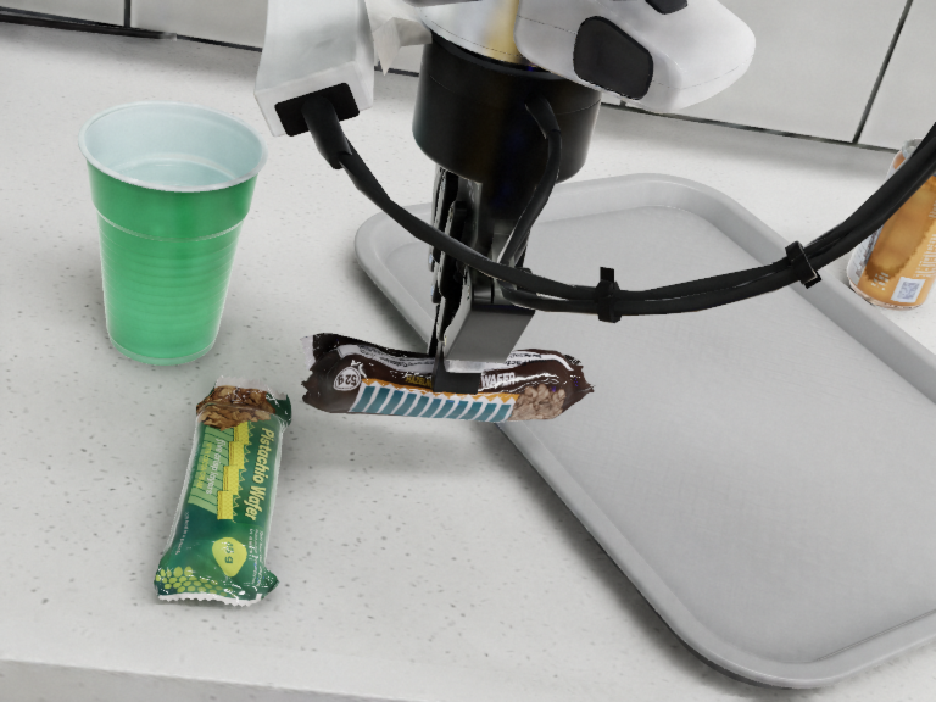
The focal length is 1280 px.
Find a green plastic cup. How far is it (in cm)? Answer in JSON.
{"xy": [189, 194], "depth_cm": 60.9}
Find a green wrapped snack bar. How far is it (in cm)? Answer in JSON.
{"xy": [210, 545], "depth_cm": 55.5}
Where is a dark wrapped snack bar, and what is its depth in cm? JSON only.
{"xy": [344, 389], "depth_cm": 58.7}
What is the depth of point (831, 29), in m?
1.024
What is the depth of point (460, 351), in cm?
54.6
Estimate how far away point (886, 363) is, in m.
0.810
